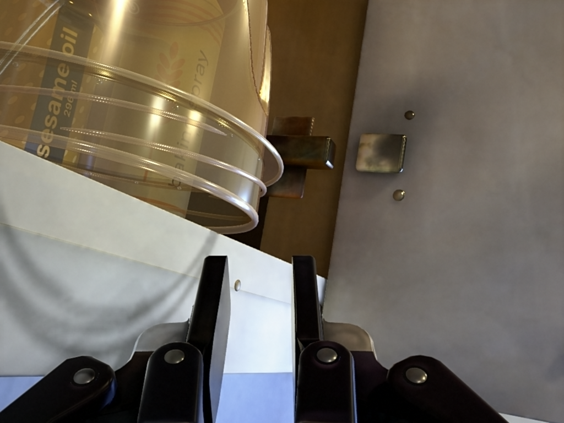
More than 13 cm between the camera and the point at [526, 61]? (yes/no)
yes
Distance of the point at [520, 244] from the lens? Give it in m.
approx. 0.285 m
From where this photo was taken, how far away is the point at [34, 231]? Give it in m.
approx. 0.133 m
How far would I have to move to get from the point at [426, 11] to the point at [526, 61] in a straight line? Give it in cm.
approx. 6.4 cm
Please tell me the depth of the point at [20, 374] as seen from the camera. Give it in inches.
approx. 5.2 in
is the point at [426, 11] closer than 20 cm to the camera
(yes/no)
no
